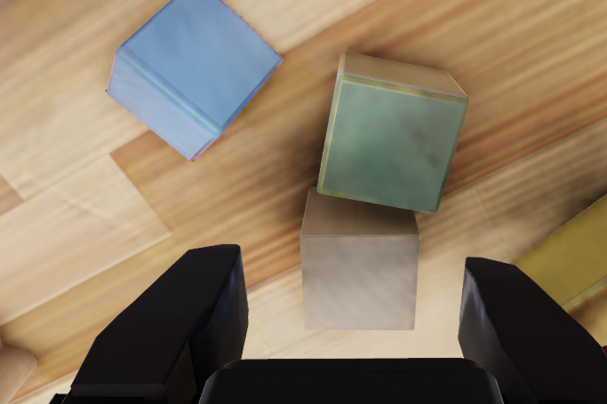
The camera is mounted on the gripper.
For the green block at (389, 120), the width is 1.2 inches.
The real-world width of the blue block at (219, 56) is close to 1.5 inches.
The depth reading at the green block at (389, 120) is 4.4 inches.
